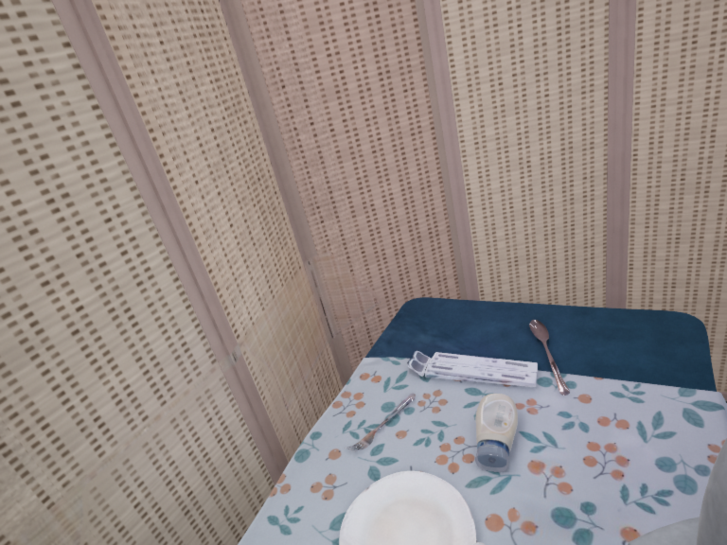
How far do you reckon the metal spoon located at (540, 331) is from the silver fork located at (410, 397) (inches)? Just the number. 13.5
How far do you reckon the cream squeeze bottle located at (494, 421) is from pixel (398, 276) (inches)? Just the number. 25.8
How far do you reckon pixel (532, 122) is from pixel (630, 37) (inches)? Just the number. 11.5
